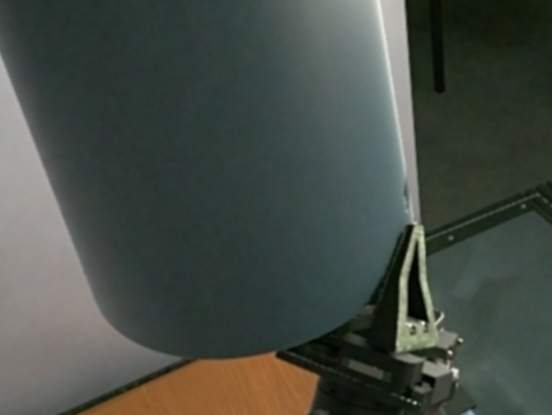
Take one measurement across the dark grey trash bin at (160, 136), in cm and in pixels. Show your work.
True size: about 18.4 cm
Edge pixels: (7, 73), (381, 14)
Size in the image = sqrt((381 - 7)^2 + (73 - 14)^2) = 379 px
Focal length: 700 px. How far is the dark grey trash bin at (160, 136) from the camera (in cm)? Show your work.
Depth = focal length * true size / size in the image = 700 * 18.4 / 379 = 34.0 cm
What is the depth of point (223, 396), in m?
1.232
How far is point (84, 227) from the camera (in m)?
0.377
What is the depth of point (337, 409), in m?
0.422
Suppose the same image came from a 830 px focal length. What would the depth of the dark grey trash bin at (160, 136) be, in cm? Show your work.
Depth = focal length * true size / size in the image = 830 * 18.4 / 379 = 40.3 cm
